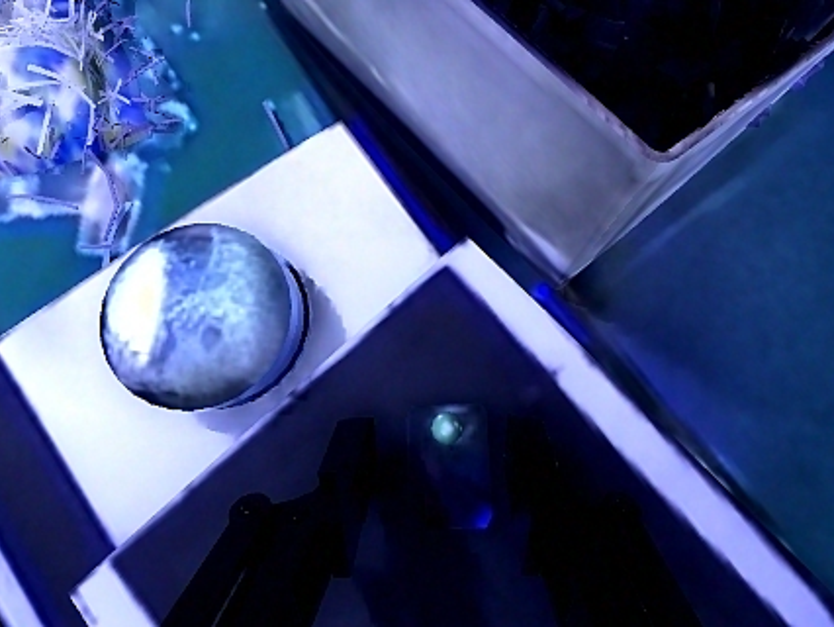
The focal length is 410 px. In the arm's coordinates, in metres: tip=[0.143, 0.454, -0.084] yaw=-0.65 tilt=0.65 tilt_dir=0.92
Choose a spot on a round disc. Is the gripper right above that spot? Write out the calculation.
Round disc: at (235, 298)
Going straight down, the gripper lands at: (441, 434)
Gap right in the image ≈ -0.055 m
Gap up in the image ≈ 0.036 m
Image right, in the arm's axes = (cos(yaw), sin(yaw)) = (cos(-0.65), sin(-0.65)) = (0.796, -0.605)
Image up, in the arm's axes = (-sin(yaw), cos(yaw)) = (0.605, 0.796)
Move = gap right × image right + gap up × image up = -0.055 × (0.796, -0.605) + 0.036 × (0.605, 0.796) = (-0.022, 0.062) m
Target = tip + move = (0.143, 0.454) + (-0.022, 0.062) = (0.121, 0.516) m
Distance to move = √((-0.022)² + 0.062²) = 0.066 m
Lined up (within 0.02 m)? 0.066 ≥ 0.02, so no
